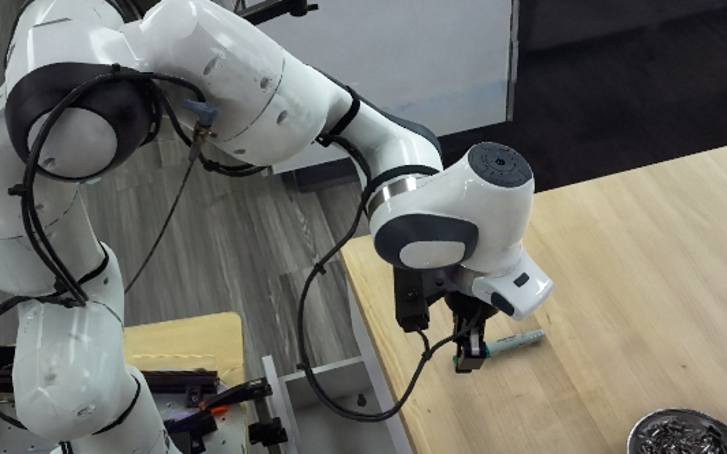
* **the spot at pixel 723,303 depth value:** 4.3 feet
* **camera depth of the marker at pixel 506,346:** 4.2 feet
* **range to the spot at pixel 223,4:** 9.4 feet
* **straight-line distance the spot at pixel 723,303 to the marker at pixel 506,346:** 1.1 feet
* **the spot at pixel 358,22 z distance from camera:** 8.3 feet
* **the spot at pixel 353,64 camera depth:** 8.5 feet
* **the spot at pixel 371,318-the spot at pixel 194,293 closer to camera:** the spot at pixel 371,318
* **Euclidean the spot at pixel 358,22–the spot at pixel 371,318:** 4.5 feet
